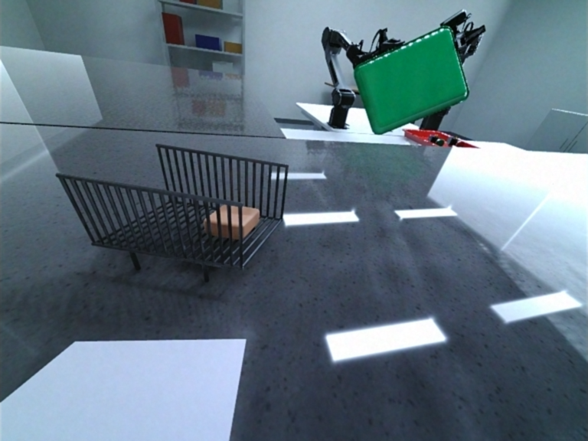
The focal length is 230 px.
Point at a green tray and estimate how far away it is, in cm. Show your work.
Location: (423, 63)
Opposite edges: (398, 46), (426, 116)
Size in pixels = √((426 − 398)² + (116 − 46)²) = 75 px
Physical size ≈ 24.5 cm
Depth = focal length × physical size / size in pixels = 230 × 24.5 / 75 = 75.1 cm
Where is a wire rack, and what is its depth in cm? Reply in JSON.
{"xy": [94, 182], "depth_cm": 14.8}
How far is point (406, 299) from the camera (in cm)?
20.5
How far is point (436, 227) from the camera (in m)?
0.31
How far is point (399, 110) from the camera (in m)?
0.77
